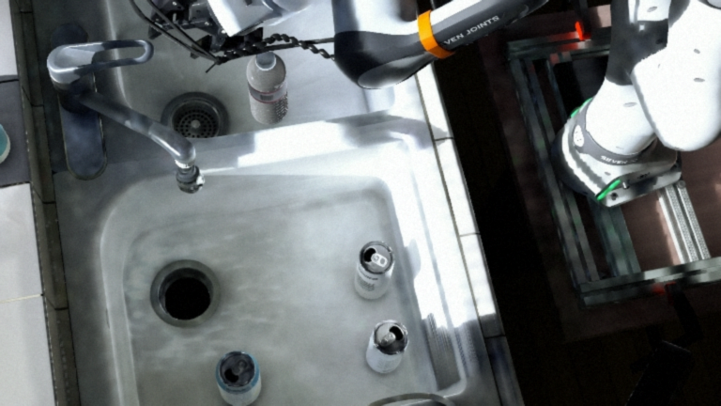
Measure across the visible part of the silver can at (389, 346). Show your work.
Actual span ≈ 5.4 cm
Edges: (370, 338), (403, 353)
Span in pixels = √((403 − 370)² + (353 − 338)²) = 36 px
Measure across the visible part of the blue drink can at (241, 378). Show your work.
Actual span ≈ 6.5 cm
Edges: (215, 378), (260, 378)
Span in pixels = 260 − 215 = 45 px
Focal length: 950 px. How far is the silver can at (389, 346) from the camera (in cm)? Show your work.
Depth = focal length × actual span ÷ span in pixels = 950 × 5.4 ÷ 36 = 142.5 cm
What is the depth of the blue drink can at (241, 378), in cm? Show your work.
Depth = focal length × actual span ÷ span in pixels = 950 × 6.5 ÷ 45 = 137.2 cm
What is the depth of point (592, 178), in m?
1.539
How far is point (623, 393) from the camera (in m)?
2.287
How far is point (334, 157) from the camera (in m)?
1.449
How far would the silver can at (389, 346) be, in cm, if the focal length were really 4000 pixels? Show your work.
Depth = focal length × actual span ÷ span in pixels = 4000 × 5.4 ÷ 36 = 600.0 cm
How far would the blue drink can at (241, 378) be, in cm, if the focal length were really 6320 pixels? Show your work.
Depth = focal length × actual span ÷ span in pixels = 6320 × 6.5 ÷ 45 = 912.9 cm
